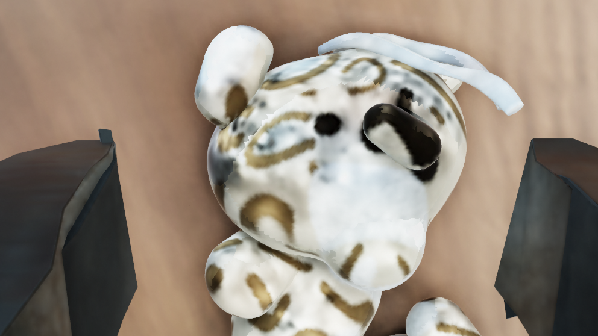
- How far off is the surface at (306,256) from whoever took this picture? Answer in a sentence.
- The surface at (306,256) is at a depth of 12.0 cm.
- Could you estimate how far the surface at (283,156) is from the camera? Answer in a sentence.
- Relative to the camera, the surface at (283,156) sits at a depth of 10.2 cm.
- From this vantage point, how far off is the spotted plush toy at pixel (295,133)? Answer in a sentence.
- From where the picture was taken, the spotted plush toy at pixel (295,133) is about 10.2 cm away.
